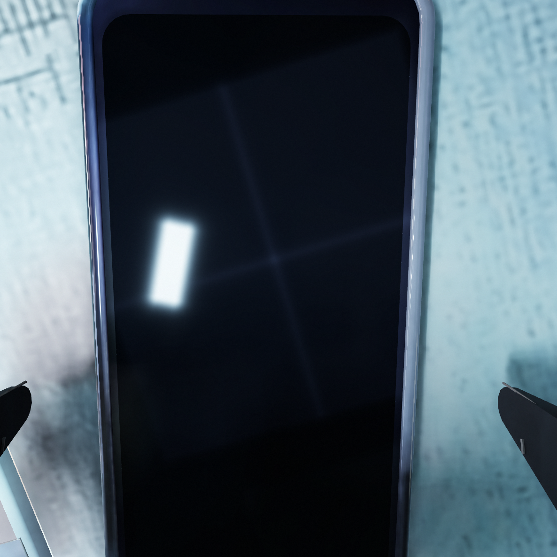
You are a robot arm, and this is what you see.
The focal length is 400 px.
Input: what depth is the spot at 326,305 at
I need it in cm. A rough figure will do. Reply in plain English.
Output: 10cm.
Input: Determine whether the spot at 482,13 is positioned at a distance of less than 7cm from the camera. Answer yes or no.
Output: no
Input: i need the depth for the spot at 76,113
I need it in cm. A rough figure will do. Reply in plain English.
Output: About 10cm.
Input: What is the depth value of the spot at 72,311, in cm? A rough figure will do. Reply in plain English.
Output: About 11cm.
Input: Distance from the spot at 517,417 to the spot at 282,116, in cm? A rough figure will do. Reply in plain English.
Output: About 8cm, straight-line.
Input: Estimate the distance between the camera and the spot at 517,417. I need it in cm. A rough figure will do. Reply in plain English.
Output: Somewhere near 8cm.
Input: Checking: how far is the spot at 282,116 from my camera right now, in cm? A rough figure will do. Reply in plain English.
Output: Roughly 9cm from the viewpoint.
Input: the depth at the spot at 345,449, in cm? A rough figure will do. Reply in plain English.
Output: The spot at 345,449 sits about 10cm away.
